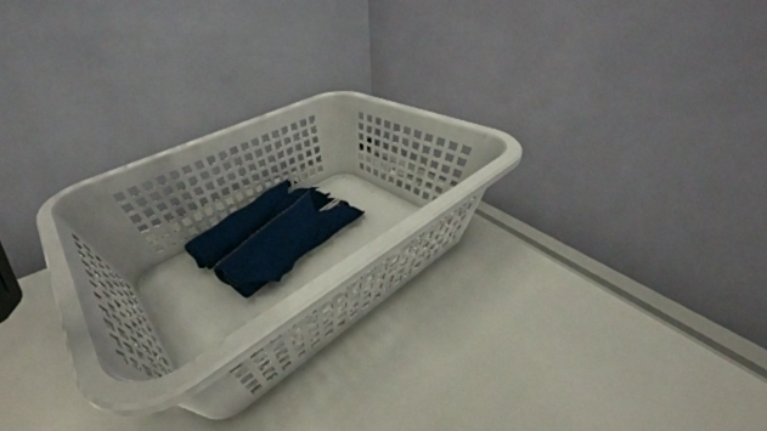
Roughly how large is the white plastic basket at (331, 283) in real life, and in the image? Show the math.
True size ~ 31.6 cm
Edges: (63, 333), (515, 167)
Size in the image = sqrt((515 - 63)**2 + (333 - 167)**2) = 482 px
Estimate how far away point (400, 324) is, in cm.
29.2
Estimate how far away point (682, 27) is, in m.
0.229
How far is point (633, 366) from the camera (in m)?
0.246
